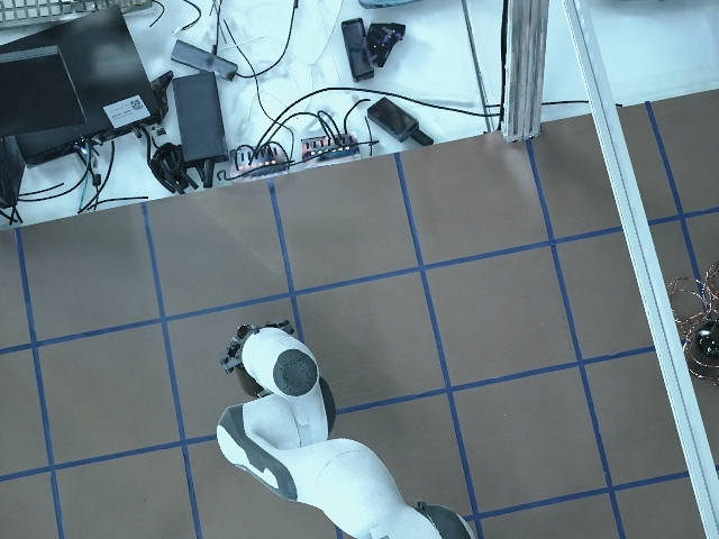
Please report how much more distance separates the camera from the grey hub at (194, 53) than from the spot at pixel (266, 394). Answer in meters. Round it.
0.8 metres.

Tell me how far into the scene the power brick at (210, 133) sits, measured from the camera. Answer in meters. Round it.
4.0 metres.

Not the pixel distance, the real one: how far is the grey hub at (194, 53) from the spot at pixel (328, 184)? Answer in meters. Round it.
0.4 metres.

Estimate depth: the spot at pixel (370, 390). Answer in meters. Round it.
3.7 metres.

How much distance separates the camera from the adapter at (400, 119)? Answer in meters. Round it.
4.0 metres.

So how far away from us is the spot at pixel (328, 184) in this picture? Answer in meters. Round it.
3.9 metres.

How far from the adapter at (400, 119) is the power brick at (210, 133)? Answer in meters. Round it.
0.4 metres.

